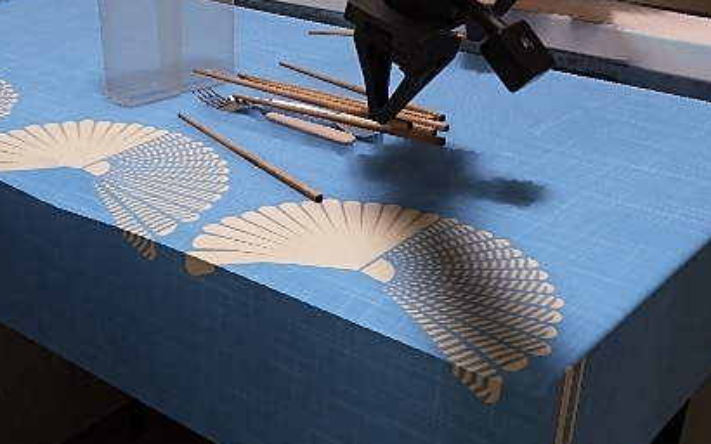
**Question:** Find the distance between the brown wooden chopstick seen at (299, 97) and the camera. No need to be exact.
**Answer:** ~87 centimetres

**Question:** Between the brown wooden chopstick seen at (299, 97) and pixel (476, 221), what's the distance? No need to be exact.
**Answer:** ~20 centimetres

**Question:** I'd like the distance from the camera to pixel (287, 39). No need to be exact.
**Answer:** ~120 centimetres

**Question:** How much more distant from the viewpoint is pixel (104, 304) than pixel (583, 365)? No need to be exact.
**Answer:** ~18 centimetres

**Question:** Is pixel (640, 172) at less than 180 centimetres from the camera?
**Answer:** Yep

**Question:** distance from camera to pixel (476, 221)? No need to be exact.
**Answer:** ~76 centimetres

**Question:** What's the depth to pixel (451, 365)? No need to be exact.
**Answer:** ~60 centimetres

